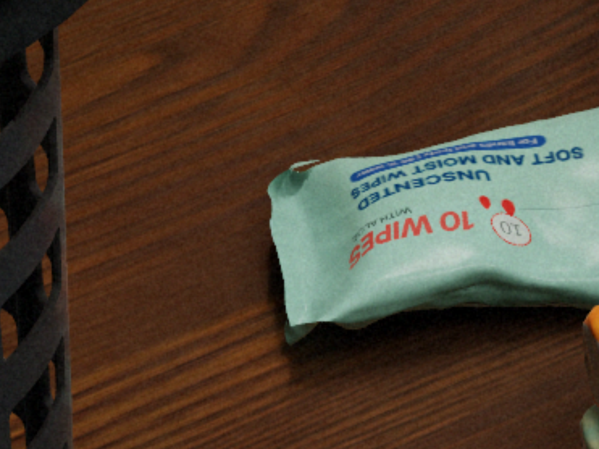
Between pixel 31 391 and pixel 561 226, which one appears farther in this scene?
pixel 561 226

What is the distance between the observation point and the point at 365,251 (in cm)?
103.7

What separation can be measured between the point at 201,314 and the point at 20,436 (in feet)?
0.20

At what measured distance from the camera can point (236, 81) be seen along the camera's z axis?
1150 mm

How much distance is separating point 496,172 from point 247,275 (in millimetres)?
68

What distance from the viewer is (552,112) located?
1120 millimetres

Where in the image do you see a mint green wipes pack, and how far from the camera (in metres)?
[417,217], 1.040 metres

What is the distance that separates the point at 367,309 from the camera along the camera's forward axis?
3.371ft

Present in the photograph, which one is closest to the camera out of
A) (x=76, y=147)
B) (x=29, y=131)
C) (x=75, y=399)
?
(x=29, y=131)

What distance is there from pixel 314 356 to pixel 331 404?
20 mm

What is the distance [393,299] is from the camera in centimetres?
102.8

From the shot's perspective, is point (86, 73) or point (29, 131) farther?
point (86, 73)

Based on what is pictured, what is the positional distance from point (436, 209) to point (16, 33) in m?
0.37

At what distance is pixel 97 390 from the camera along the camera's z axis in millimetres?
1044

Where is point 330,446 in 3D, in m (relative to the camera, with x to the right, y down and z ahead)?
(0.007, 0.051, 1.014)

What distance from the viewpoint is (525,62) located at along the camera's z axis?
114.1 centimetres

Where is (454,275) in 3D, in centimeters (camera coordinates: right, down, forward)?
(3.6, 1.2, 102.8)

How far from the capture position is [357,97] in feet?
3.73
